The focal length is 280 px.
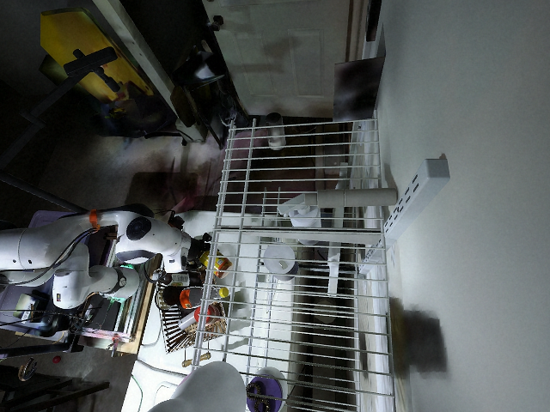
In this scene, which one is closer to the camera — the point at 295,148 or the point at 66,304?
the point at 66,304

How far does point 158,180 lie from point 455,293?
264.2 cm

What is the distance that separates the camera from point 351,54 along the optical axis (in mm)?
1757

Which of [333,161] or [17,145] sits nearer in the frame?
[17,145]

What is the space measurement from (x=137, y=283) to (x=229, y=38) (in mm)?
1542

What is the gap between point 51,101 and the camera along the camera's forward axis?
3.536 ft

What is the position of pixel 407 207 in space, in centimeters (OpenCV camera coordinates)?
(15.6, 0.1, 34.0)

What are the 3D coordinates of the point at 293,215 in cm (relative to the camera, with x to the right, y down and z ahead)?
(4.4, 2.4, 70.2)

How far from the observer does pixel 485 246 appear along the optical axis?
21.0 cm

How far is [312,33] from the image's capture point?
64.10 inches

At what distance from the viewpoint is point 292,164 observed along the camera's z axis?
238.3cm

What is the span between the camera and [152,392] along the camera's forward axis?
107.1 centimetres

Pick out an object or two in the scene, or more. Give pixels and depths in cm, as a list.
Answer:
- washing machine [129, 404]: 111.4 cm
- slatted basket [185, 345]: 103.6 cm
- cylinder [383, 196]: 46.0 cm

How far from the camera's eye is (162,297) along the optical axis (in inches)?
42.19

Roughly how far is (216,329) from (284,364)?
0.291m

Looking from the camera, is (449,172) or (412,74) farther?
(412,74)

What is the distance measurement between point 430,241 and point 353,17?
1.639 m

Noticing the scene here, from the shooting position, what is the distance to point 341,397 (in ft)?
5.379
